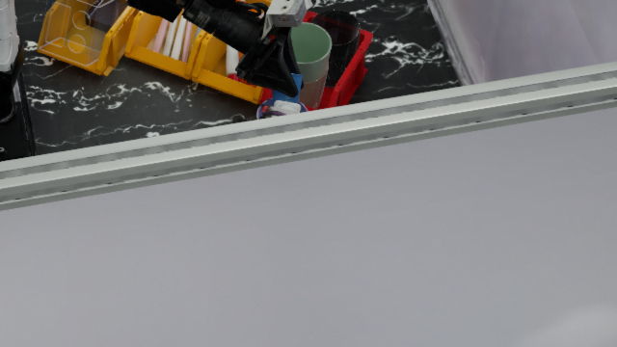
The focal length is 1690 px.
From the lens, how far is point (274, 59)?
2416 mm

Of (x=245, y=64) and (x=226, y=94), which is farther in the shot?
(x=226, y=94)

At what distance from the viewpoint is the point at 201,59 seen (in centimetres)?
272.3

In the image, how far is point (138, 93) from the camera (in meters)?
2.75

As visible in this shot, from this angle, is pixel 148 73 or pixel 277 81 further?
pixel 148 73

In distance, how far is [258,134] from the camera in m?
1.45

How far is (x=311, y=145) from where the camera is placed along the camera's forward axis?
146.2 centimetres

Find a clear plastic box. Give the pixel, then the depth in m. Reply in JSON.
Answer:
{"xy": [87, 27], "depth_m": 2.765}

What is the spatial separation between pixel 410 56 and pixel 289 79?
1.390 ft

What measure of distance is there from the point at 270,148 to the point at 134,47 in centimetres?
136.0

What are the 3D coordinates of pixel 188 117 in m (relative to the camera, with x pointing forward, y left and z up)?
(2.722, 0.193, 0.091)

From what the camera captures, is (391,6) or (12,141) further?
(391,6)

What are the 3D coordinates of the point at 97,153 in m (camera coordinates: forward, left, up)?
(1.422, 0.177, 0.017)

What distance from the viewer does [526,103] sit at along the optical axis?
4.853 feet

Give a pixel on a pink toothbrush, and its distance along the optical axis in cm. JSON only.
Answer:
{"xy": [158, 42], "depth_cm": 279.7}

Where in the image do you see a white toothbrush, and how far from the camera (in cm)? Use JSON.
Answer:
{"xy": [178, 36], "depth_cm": 278.7}

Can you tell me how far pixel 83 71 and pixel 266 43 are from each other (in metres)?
0.49

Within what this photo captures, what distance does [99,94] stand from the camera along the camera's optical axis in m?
2.75

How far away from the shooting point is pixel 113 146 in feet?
4.68

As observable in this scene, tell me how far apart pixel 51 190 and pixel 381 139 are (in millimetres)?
287
